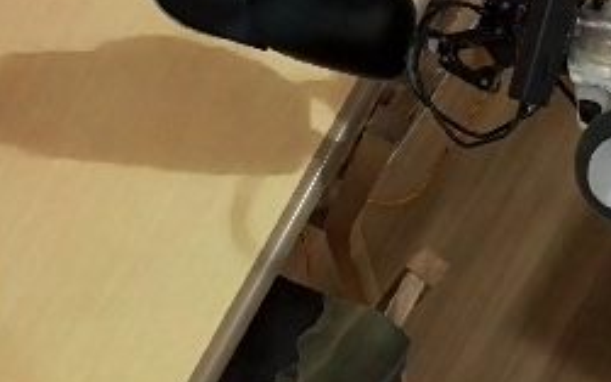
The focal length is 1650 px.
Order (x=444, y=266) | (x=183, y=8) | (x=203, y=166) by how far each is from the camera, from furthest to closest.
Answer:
(x=203, y=166) > (x=444, y=266) > (x=183, y=8)

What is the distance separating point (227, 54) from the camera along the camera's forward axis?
1870 mm

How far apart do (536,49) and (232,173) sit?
0.493 m

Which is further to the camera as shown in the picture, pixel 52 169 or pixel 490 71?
pixel 52 169

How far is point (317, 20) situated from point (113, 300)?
0.426 meters

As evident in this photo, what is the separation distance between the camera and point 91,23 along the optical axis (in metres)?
1.886

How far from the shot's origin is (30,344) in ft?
5.815

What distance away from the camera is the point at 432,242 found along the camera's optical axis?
2.598 meters

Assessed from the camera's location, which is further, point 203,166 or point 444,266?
point 203,166

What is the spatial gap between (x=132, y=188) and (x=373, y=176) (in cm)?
27.0

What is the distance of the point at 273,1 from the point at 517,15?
22.8cm

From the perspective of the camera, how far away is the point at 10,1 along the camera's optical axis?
1896 millimetres

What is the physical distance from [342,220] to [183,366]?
1.302 ft

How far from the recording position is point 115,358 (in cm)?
176.5

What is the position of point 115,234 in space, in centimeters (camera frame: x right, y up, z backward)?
(-20.7, -4.8, -180.8)

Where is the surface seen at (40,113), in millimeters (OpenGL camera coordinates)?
(-296, 86, -1854)

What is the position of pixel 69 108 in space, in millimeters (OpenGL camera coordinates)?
(-263, 92, -1855)

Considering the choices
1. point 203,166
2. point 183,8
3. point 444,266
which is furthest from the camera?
point 203,166

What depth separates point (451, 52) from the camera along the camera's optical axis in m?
1.575

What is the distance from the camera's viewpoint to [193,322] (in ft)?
5.824

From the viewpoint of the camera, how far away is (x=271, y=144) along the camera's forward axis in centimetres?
183.6

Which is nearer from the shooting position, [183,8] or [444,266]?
[183,8]

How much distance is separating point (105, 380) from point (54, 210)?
0.658 feet
